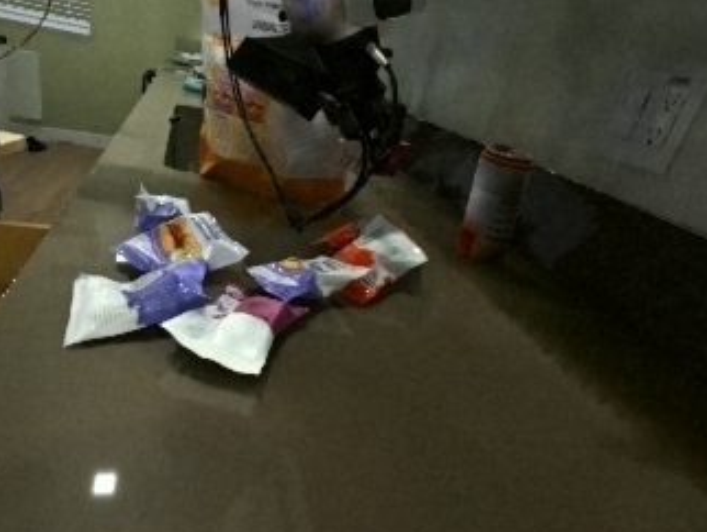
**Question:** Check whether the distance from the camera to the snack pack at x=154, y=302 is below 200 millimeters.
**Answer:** No.

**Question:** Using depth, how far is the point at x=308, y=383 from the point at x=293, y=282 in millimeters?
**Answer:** 97 millimeters.

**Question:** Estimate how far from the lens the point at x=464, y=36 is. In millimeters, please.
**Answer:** 973 millimeters.

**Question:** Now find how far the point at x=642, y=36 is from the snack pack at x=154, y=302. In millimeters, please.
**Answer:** 629 millimeters.

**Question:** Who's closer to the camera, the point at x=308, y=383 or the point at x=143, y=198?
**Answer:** The point at x=308, y=383.

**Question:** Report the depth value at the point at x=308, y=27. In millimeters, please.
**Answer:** 430 millimeters.

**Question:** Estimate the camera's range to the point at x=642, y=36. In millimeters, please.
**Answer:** 612 millimeters.

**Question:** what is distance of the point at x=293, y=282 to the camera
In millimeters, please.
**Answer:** 393 millimeters.

